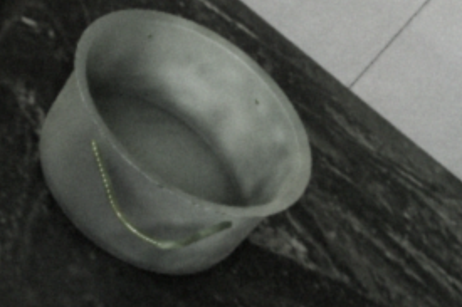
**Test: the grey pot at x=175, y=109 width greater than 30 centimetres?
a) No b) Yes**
a

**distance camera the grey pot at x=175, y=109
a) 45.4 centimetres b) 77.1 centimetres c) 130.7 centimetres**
a

